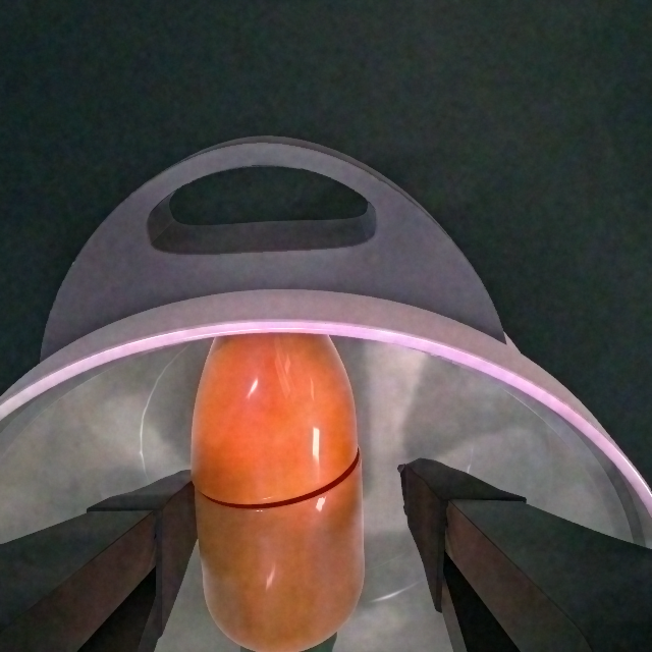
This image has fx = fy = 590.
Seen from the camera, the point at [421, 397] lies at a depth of 13 centimetres.
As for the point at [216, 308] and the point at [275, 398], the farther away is the point at [275, 398].
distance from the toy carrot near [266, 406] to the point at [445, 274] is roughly 4 centimetres
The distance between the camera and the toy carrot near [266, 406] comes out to 10 centimetres.
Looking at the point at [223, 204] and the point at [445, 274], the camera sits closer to the point at [445, 274].
